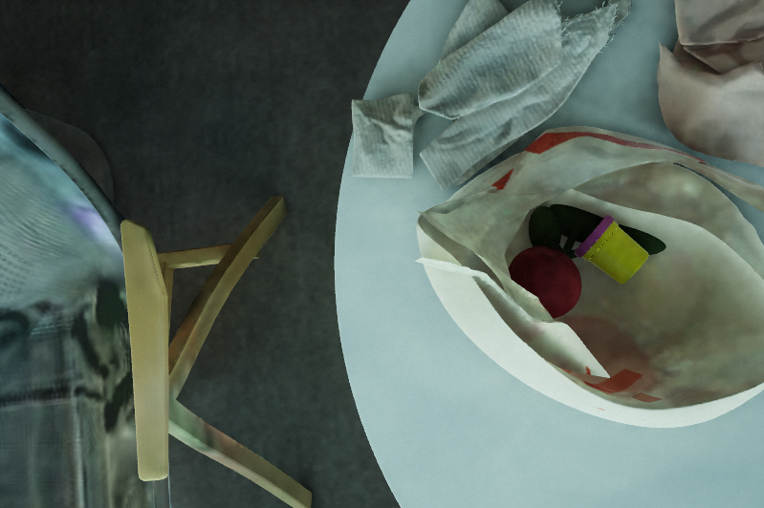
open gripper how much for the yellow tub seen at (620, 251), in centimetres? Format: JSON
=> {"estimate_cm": 5.6}
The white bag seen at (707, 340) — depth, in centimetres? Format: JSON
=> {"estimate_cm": 84.6}
